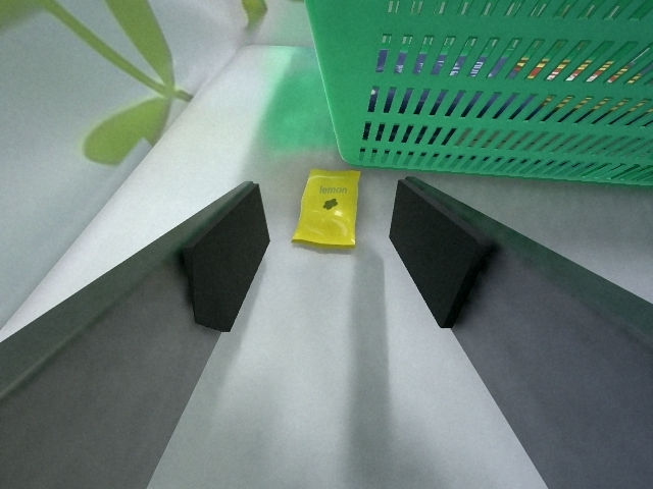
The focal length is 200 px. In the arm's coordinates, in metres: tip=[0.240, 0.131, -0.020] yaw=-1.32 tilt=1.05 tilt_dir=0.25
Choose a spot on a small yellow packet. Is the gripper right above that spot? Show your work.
Small yellow packet: pixel (337, 224)
Spot straight below the gripper: (329, 240)
Error right in the image: about 0.004 m
Error up in the image: about 0.007 m
Image right, in the arm's axes = (cos(yaw), sin(yaw)) = (cos(-1.32), sin(-1.32)) = (0.248, -0.969)
Image up, in the arm's axes = (-sin(yaw), cos(yaw)) = (0.969, 0.248)
Move = error right * image right + error up * image up = 0.004 * (0.248, -0.969) + 0.007 * (0.969, 0.248) = (0.008, -0.002) m
Goal = tip + move = (0.240, 0.131) + (0.008, -0.002) = (0.248, 0.129) m
Distance to move = sqrt(0.008^2 + (-0.002)^2) = 0.008 m
Lined up (within 0.02 m)? 0.008 < 0.02, so yes
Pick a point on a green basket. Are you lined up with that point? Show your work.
Green basket: pixel (625, 33)
Spot straight below the gripper: (329, 240)
Error right in the image: about 0.098 m
Error up in the image: about 0.034 m
Image right, in the arm's axes = (cos(yaw), sin(yaw)) = (cos(-1.32), sin(-1.32)) = (0.248, -0.969)
Image up, in the arm's axes = (-sin(yaw), cos(yaw)) = (0.969, 0.248)
Move = error right * image right + error up * image up = 0.098 * (0.248, -0.969) + 0.034 * (0.969, 0.248) = (0.057, -0.087) m
Goal = tip + move = (0.240, 0.131) + (0.057, -0.087) = (0.297, 0.044) m
Distance to move = sqrt(0.057^2 + (-0.087)^2) = 0.104 m
Lined up (within 0.02 m)? 0.104 >= 0.02, so no
